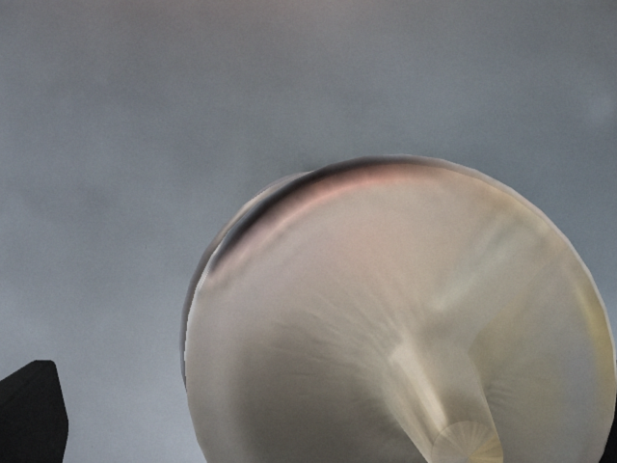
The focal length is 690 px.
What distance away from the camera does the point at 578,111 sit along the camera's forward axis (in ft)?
0.753

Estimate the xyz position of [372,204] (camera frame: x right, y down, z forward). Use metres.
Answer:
(0.007, -0.003, 0.076)

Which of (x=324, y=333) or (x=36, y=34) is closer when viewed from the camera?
(x=324, y=333)

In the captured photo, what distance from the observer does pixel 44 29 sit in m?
0.223

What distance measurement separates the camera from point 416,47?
22.6cm

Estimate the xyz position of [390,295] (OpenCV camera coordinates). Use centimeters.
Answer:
(0.9, 0.7, 7.3)

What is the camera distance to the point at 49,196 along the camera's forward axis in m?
0.228

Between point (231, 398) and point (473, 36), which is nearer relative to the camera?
point (231, 398)

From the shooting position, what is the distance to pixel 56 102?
225 millimetres

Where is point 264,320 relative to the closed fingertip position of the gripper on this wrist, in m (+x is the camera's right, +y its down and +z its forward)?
(-0.008, -0.014, -0.027)

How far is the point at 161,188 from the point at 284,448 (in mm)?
164

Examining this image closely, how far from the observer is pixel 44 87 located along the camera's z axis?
225mm

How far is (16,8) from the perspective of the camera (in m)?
0.222

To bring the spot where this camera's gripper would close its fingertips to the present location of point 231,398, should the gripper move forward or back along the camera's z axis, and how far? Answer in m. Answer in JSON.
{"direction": "back", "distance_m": 0.026}

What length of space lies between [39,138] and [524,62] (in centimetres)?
16.3

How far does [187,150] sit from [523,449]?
0.567ft

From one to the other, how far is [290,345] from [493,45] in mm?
180

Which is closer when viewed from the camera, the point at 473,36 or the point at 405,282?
the point at 405,282

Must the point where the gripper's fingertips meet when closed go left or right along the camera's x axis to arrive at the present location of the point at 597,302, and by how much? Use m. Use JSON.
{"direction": "right", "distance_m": 0.029}

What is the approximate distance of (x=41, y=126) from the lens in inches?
8.88

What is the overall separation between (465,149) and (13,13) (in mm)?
155

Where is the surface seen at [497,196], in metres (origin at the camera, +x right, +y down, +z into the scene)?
(0.021, -0.004, 0.076)

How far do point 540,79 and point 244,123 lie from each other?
99 millimetres

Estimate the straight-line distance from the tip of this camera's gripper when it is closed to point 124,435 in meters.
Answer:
0.156

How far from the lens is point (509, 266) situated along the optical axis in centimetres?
7.5
